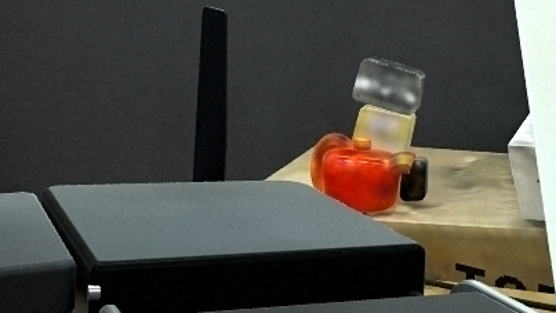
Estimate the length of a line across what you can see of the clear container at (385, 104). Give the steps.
Real size ≈ 10.7 cm
Edges: (353, 97), (415, 112)
Size in the image = √((415 - 353)² + (112 - 97)²) = 64 px
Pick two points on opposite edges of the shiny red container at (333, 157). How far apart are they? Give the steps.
Real size ≈ 15.3 cm
Edges: (311, 157), (398, 186)
Size in the image = √((398 - 311)² + (186 - 157)²) = 92 px
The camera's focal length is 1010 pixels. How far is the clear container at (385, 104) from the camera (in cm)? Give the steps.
Depth = focal length · real size / size in the image = 1010 · 10.7 / 64 = 168.9 cm
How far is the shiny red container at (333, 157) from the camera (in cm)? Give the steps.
Depth = focal length · real size / size in the image = 1010 · 15.3 / 92 = 168.0 cm
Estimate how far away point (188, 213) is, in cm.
38.5
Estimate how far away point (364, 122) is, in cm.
169.8
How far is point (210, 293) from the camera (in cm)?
32.6
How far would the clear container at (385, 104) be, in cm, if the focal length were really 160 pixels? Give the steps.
Depth = focal length · real size / size in the image = 160 · 10.7 / 64 = 26.8 cm
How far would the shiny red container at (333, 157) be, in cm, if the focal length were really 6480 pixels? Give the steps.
Depth = focal length · real size / size in the image = 6480 · 15.3 / 92 = 1077.7 cm
